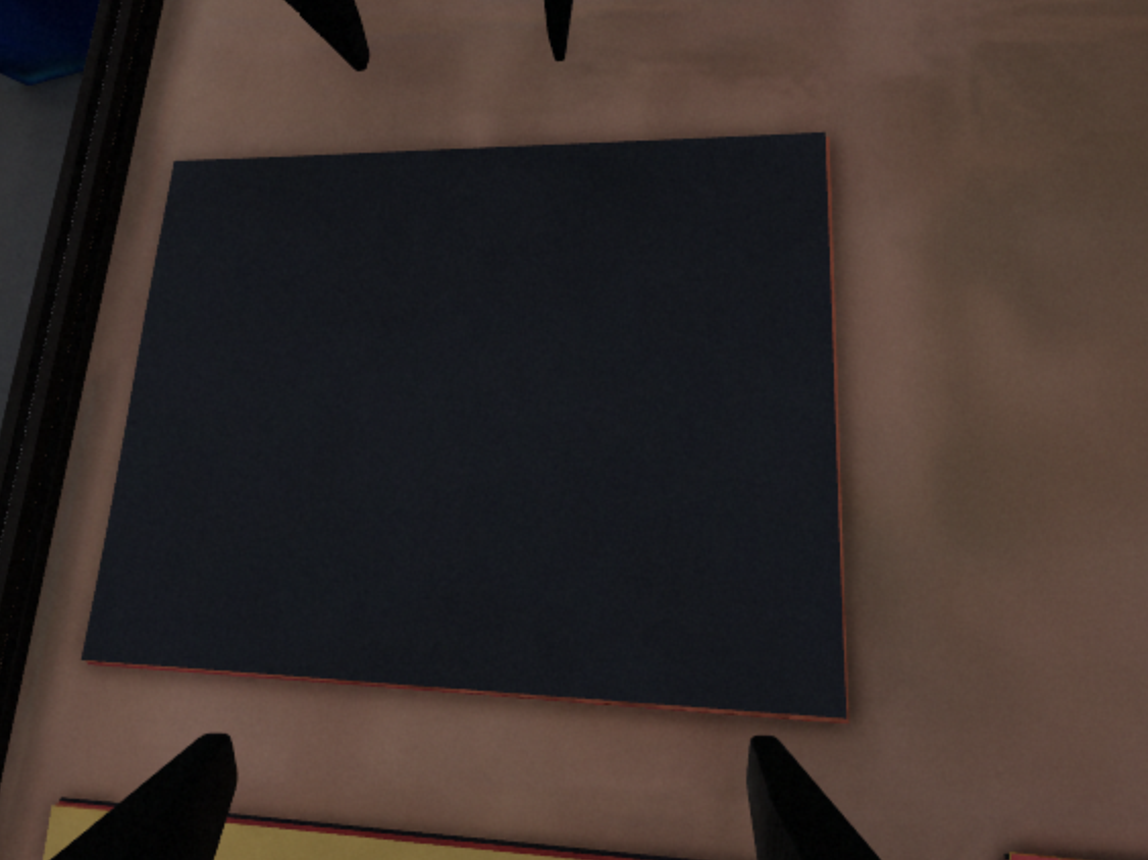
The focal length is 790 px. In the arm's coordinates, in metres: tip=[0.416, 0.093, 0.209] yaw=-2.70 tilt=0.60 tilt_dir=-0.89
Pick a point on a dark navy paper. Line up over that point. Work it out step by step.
Dark navy paper: pixel (531, 386)
Spot straight below the gripper: (619, 648)
Offset right in the picture ≈ -0.035 m
Offset up in the picture ≈ 0.102 m
Picture right, in the arm's axes = (cos(yaw), sin(yaw)) = (cos(-2.70), sin(-2.70)) = (-0.904, -0.427)
Picture up, in the arm's axes = (-sin(yaw), cos(yaw)) = (0.427, -0.904)
Move = offset right × picture right + offset up × picture up = -0.035 × (-0.904, -0.427) + 0.102 × (0.427, -0.904) = (0.075, -0.077) m
Target = tip + move = (0.416, 0.093) + (0.075, -0.077) = (0.491, 0.016) m
Distance to move = √(0.075² + (-0.077)²) = 0.107 m
Lined up already (within 0.02 m)? 0.107 ≥ 0.02, so no
